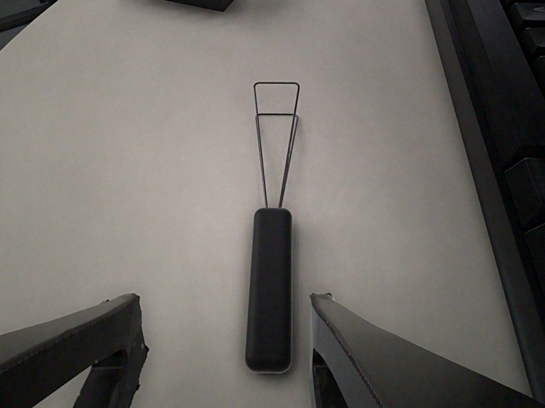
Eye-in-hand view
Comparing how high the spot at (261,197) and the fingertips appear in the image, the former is higher.
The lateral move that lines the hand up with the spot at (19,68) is 11.0 centimetres left.
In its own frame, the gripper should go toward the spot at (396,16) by 7.7 centimetres right and 7.7 centimetres up.
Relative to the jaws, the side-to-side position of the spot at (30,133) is 9.0 centimetres left.
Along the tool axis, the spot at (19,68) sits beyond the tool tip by 13.1 centimetres.
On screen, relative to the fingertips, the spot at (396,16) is higher.
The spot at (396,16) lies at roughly 23.6 centimetres from the camera.
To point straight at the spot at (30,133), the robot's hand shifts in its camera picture up.
